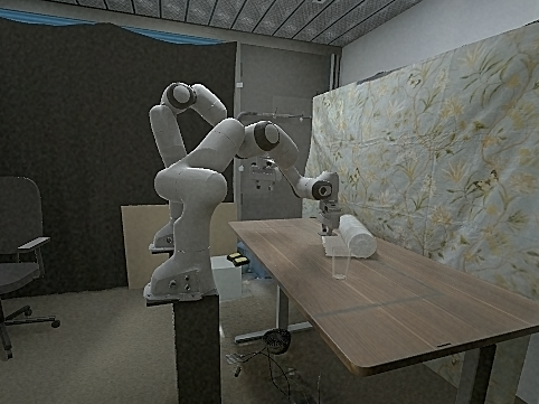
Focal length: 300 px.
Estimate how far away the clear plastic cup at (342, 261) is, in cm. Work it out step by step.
Actual size ~ 12.4 cm
Edges: (342, 246), (342, 279)
Apparent size = 279 - 246 = 33 px
Distance = focal length * actual size / apparent size = 300 * 12.4 / 33 = 112.7 cm
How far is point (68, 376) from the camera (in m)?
1.811
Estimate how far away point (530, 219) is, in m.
1.010
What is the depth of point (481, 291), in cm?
103.5
